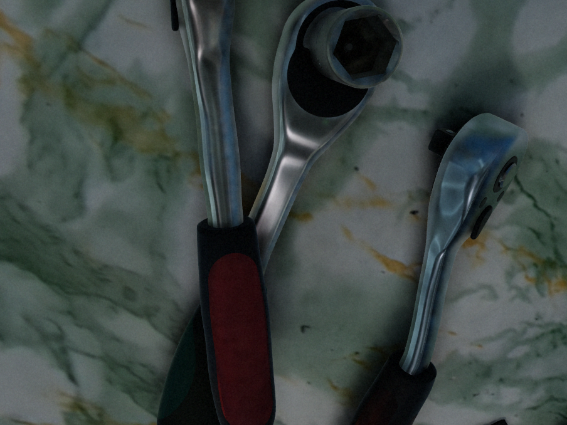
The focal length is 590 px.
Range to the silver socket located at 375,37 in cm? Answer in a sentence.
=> The image puts the silver socket located at 375,37 at a depth of 13.5 cm.
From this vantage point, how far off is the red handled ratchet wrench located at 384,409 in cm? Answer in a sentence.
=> The red handled ratchet wrench located at 384,409 has a depth from the camera of 18.7 cm.
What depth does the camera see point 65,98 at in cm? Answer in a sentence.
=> The distance from the camera to point 65,98 comes out to 16.4 cm.
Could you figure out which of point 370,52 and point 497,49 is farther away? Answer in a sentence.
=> In terms of distance to the camera, between point 370,52 and point 497,49 the larger belongs to point 497,49.
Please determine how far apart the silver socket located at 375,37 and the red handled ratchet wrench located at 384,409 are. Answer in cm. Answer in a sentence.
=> In the real scene, the silver socket located at 375,37 and the red handled ratchet wrench located at 384,409 are separated by 11.6 cm, point to point.
